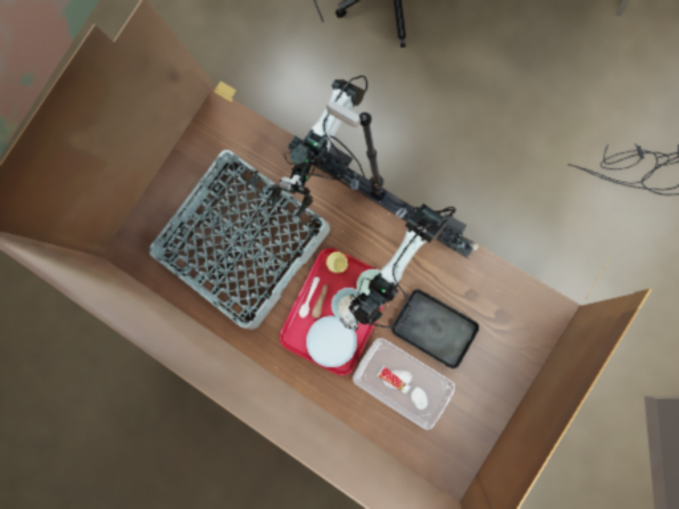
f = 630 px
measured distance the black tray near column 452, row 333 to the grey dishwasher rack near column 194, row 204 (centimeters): 109
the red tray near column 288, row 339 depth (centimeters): 236
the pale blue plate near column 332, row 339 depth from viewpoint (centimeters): 233
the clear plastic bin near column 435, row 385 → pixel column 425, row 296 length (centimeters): 32
